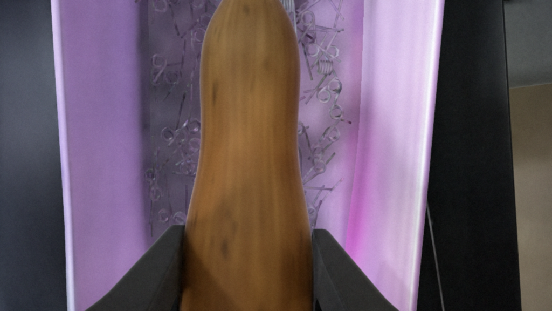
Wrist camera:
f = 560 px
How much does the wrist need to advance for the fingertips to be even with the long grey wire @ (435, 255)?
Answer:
about 1.3 in
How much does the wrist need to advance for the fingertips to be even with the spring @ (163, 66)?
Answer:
about 1.8 in
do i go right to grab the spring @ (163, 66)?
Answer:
no
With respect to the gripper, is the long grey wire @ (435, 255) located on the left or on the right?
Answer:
right
